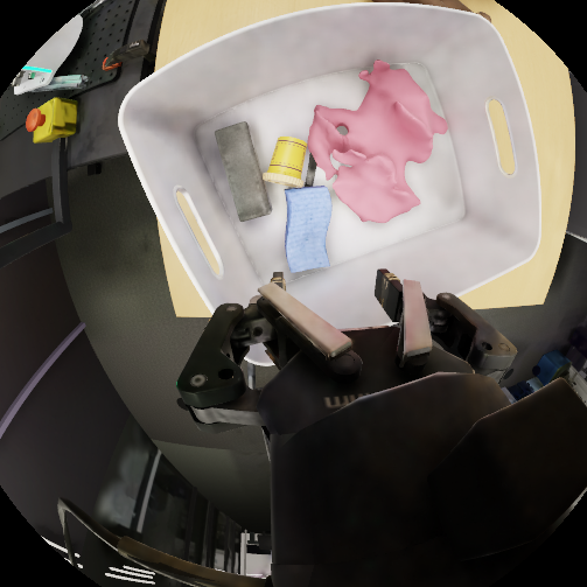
<question>what is distance of the pink cloth @ (376,187) to the camera
a) 28 cm b) 6 cm c) 13 cm d) 3 cm</question>
<answer>a</answer>
<question>need distance the dark grey block @ (240,149) to the pink cloth @ (376,187)
a) 17 cm b) 37 cm c) 8 cm d) 4 cm</question>
<answer>a</answer>
<question>Which one's nearer, the yellow can @ (294,158) or the surface at (258,51)?
a) the yellow can @ (294,158) b) the surface at (258,51)</question>
<answer>b</answer>
<question>Tell me the distance from the viewpoint to the blue sponge @ (314,228).
a) 18 cm b) 31 cm c) 10 cm d) 54 cm</question>
<answer>b</answer>
<question>Estimate how far the blue sponge @ (314,228) lies from the surface at (411,46) in the physical scene.
a) 29 cm b) 5 cm c) 9 cm d) 16 cm</question>
<answer>a</answer>
<question>Is the surface at (147,104) farther from the camera than the dark grey block @ (240,149), or is it the other way around?
a) the dark grey block @ (240,149) b) the surface at (147,104)</question>
<answer>a</answer>
